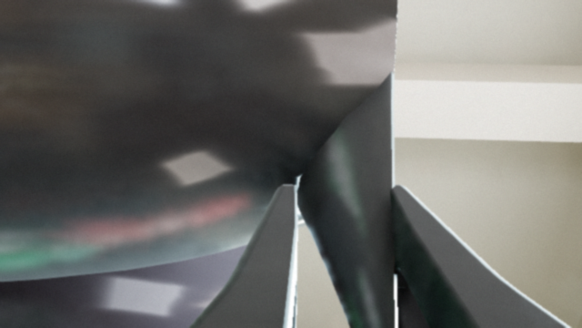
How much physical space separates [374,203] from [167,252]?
0.048 metres

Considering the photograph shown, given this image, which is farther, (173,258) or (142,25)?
(173,258)

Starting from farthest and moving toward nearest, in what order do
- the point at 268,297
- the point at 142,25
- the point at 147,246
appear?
the point at 147,246 → the point at 142,25 → the point at 268,297

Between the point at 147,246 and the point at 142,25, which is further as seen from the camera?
the point at 147,246

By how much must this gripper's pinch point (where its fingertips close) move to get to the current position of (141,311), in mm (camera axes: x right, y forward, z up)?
(-74, 121, -55)

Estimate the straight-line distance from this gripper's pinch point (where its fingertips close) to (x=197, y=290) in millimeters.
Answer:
147

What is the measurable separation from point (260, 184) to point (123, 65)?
33 mm

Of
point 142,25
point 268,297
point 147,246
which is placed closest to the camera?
point 268,297

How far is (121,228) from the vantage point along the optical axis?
0.314 feet

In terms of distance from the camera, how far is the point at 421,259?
0.068 metres

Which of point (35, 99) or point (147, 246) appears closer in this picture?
point (35, 99)

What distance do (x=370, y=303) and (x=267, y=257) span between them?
27 mm

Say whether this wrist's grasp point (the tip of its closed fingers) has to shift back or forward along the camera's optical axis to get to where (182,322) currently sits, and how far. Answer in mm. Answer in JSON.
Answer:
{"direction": "forward", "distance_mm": 123}

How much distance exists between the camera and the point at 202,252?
0.115 metres

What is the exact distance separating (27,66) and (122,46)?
1.5 centimetres

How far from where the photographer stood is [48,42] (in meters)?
0.077

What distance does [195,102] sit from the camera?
0.083m

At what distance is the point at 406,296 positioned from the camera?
0.274 ft

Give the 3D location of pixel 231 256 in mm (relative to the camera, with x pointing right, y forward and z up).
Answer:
(-29, 240, -44)

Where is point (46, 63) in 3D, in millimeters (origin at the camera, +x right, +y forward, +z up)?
(-38, 77, 16)

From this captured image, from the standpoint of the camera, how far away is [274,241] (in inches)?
2.69

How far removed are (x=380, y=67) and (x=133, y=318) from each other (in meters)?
0.171

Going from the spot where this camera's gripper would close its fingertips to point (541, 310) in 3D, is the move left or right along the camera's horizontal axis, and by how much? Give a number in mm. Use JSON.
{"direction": "right", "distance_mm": 18}

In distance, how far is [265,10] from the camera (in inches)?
3.28

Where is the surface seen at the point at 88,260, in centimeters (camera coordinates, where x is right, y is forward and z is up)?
(-4.2, 10.5, -2.0)

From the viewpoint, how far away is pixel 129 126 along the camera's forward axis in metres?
0.083

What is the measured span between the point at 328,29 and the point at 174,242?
0.174ft
